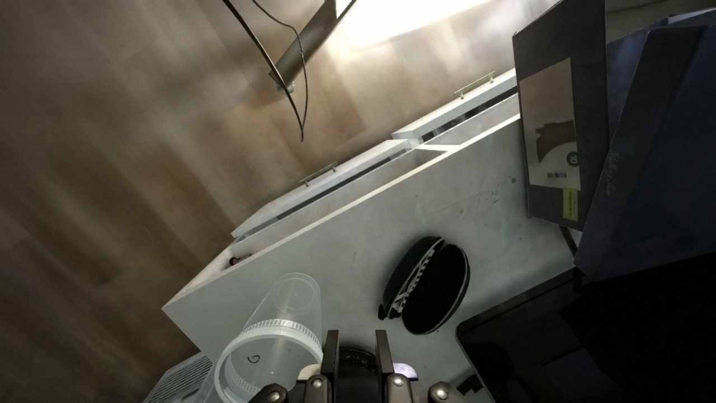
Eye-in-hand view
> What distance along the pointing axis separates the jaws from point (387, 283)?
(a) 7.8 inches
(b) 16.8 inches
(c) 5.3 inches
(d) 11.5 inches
(a)
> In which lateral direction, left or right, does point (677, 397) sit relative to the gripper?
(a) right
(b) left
(a)
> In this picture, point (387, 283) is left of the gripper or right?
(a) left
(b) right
(b)
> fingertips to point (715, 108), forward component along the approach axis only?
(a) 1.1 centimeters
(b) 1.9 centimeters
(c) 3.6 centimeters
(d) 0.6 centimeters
(c)
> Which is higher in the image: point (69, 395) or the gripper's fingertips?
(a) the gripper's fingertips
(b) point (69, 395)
(a)
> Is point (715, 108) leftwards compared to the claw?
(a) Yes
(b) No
(b)
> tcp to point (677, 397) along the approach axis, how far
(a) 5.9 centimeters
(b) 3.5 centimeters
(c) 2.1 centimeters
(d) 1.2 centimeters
(a)
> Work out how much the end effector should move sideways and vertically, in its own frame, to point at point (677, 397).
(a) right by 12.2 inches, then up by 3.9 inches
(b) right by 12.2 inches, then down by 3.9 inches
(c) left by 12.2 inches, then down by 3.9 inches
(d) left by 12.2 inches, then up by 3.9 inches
(b)
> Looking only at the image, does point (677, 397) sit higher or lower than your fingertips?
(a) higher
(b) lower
(b)
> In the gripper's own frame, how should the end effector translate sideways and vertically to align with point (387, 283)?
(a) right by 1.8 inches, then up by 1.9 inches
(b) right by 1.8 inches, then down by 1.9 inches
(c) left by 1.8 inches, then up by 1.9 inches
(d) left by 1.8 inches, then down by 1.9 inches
(b)
